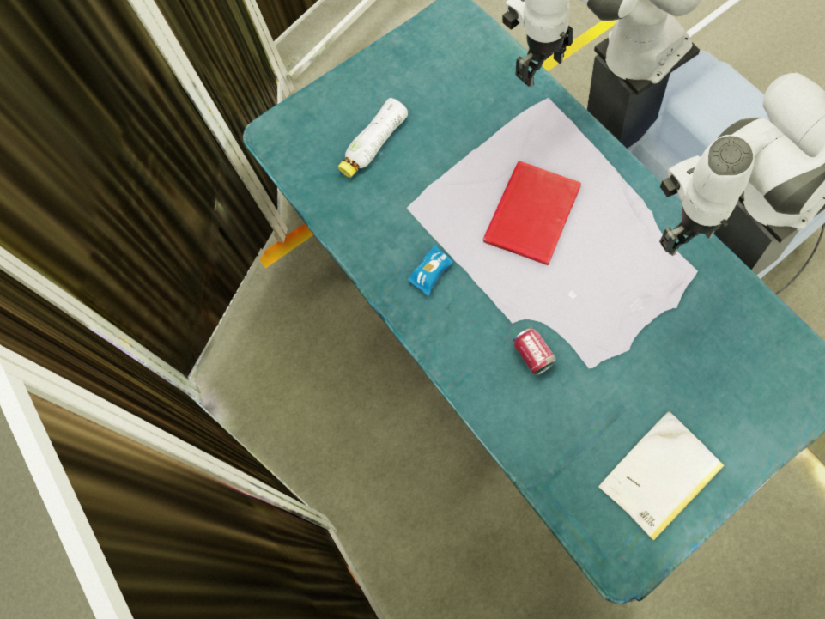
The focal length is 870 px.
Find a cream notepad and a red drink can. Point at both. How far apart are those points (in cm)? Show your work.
Cream notepad: pixel (652, 489), depth ≈ 177.3 cm
Red drink can: pixel (530, 344), depth ≈ 186.0 cm
Gap across the image ≈ 37.2 cm
Depth gap = 186.0 − 177.3 = 8.7 cm
Total distance = √(gap across the image² + depth gap²) = √(37.2² + 8.7²) = 38.2 cm
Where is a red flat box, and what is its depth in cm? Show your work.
Position in the image: (530, 192)
Edges: (500, 199), (564, 225)
Span in pixels = √((564 − 500)² + (225 − 199)²) = 69 px
True span ≈ 16.3 cm
Distance from the camera = focal length × true span ÷ span in pixels = 870 × 16.3 ÷ 69 = 205.5 cm
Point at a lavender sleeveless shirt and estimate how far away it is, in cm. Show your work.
Position in the image: (617, 274)
Edges: (475, 149), (640, 330)
Span in pixels = √((640 − 475)² + (330 − 149)²) = 245 px
True span ≈ 58.6 cm
Distance from the camera = focal length × true span ÷ span in pixels = 870 × 58.6 ÷ 245 = 208.1 cm
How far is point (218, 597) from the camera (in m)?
1.09
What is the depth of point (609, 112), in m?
2.34
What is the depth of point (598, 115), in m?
2.42
